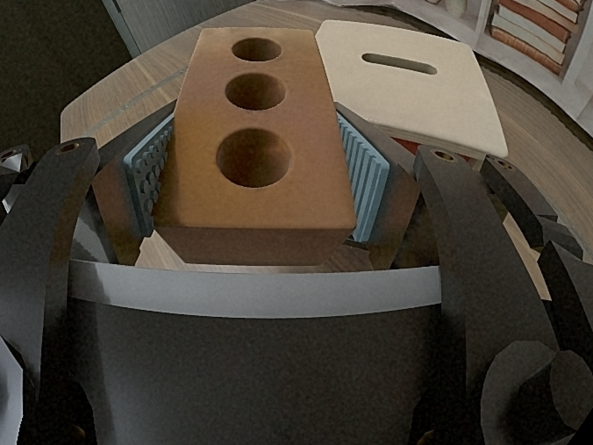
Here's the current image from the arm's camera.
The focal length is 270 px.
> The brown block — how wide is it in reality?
Maybe 51 millimeters.
